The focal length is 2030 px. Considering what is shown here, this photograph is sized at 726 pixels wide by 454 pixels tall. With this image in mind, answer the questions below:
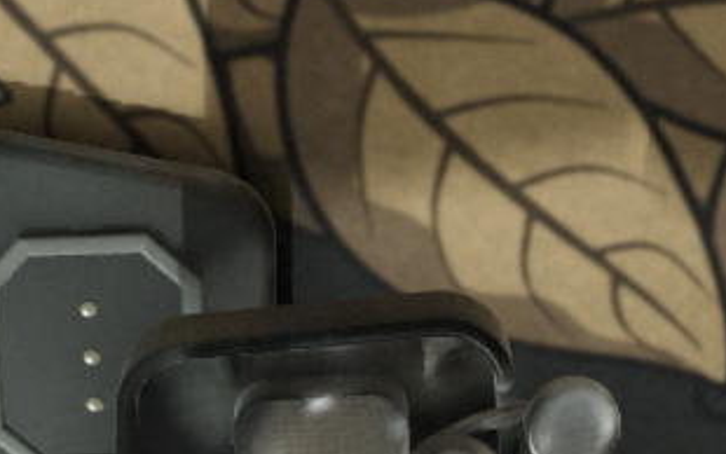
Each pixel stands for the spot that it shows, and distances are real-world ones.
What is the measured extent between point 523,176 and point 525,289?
0.012 m

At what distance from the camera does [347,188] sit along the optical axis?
8.06 inches

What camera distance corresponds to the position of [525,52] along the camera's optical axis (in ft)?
0.657

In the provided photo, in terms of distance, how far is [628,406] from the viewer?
0.215m

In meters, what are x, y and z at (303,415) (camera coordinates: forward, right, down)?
(0.164, -0.005, 0.015)

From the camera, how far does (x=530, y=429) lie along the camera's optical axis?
160mm

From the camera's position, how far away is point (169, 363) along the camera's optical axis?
163mm

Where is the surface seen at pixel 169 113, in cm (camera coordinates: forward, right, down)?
(20.1, -1.9, -1.1)

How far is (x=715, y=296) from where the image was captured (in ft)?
0.690

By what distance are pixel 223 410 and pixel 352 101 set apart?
0.145ft

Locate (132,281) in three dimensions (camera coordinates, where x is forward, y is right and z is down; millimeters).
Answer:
(201, -23, 5)

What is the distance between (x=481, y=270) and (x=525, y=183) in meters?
0.010

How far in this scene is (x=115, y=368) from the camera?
204 mm

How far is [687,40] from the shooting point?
0.200 meters

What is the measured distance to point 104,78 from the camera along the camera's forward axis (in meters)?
0.200
